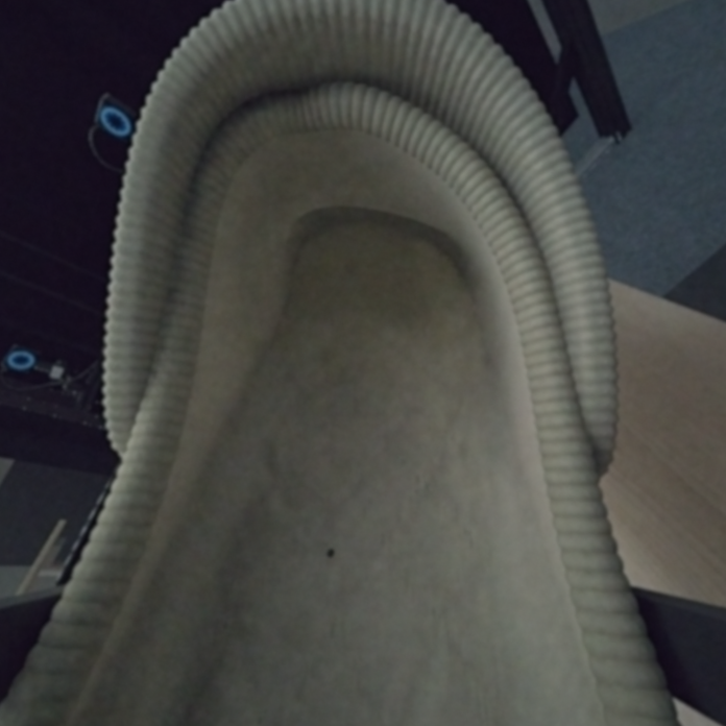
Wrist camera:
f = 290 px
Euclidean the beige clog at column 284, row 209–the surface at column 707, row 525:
25 cm
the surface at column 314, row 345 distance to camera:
12 cm
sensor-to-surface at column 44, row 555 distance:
114 cm
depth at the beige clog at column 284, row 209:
10 cm
